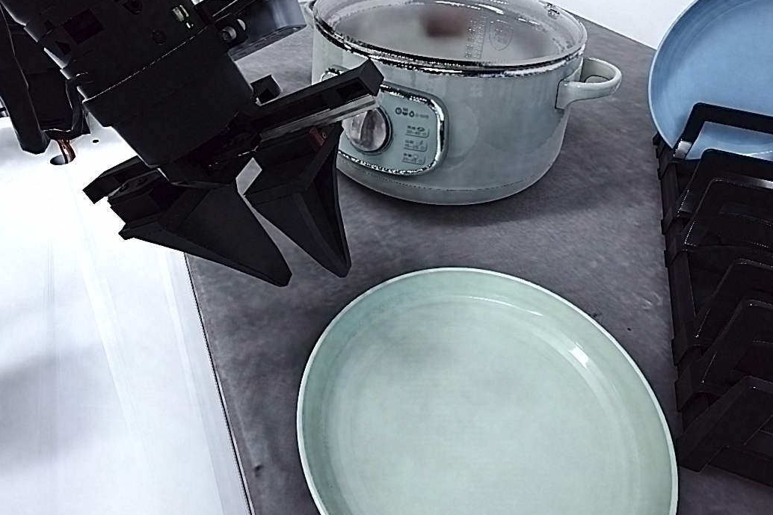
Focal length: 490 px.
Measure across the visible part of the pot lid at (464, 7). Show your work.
Actual size ≈ 21.3 cm
Edges: (313, 7), (559, 7)
Apparent size = 559 − 313 = 246 px
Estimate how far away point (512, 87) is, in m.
0.358
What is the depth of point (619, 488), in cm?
25.3
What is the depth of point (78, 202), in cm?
40.6
